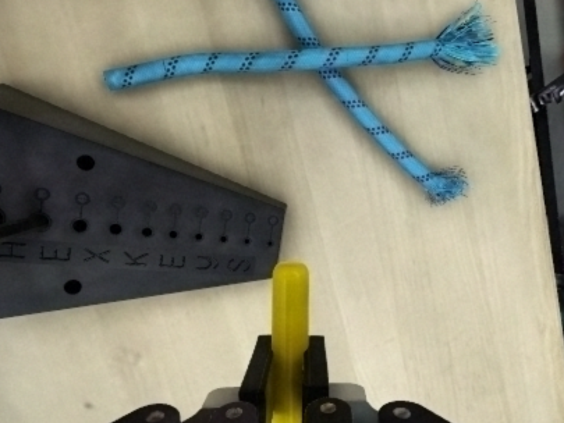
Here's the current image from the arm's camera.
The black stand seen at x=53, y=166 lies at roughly 24.6 centimeters from the camera.
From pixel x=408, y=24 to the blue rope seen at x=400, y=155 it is 9.8 centimeters.
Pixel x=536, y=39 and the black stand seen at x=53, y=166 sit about 50.4 centimeters from each other.
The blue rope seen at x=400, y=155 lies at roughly 29.3 centimeters from the camera.
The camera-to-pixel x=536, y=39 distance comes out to 44.7 centimeters.
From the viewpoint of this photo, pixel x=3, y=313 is 24.9 centimeters away.
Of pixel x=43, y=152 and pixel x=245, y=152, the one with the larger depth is pixel x=245, y=152.
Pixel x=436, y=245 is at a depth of 31.7 centimeters.
